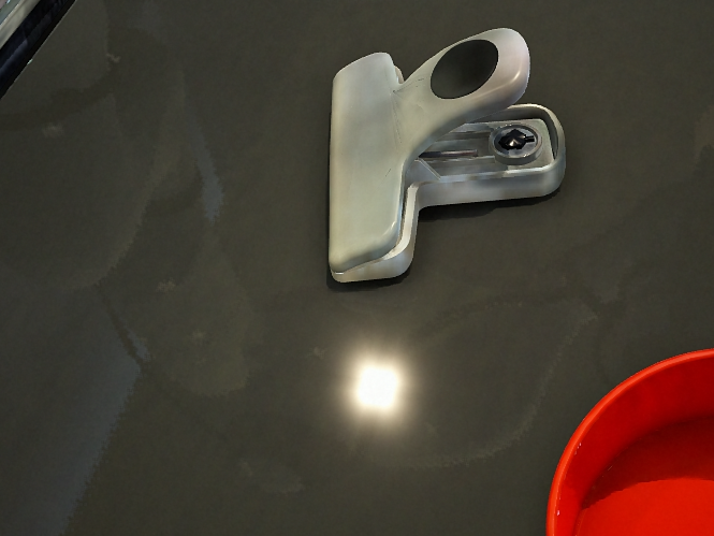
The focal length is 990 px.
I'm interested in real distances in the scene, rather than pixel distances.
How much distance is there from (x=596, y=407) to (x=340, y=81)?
0.171m

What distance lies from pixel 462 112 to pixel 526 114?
0.146 ft

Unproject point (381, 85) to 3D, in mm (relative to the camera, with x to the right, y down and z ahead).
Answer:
(8, -58, 314)

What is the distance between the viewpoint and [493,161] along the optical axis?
301 millimetres

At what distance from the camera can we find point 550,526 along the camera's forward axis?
0.605 feet

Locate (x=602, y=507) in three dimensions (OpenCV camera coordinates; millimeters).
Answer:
(54, 52, 216)

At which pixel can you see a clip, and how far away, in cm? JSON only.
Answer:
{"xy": [423, 154], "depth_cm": 30.0}

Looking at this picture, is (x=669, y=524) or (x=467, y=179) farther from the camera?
(x=467, y=179)

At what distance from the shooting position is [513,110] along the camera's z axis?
1.023 ft

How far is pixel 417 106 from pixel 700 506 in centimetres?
13.6

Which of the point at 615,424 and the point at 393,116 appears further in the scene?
the point at 393,116

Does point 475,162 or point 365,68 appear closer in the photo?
point 475,162

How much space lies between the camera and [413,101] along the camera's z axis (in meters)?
0.291

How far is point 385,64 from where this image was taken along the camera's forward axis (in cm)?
32.0

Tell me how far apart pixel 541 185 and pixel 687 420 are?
0.097 metres

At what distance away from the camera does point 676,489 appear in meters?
0.214

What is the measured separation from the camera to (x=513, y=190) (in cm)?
29.7

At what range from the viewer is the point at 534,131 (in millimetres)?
305
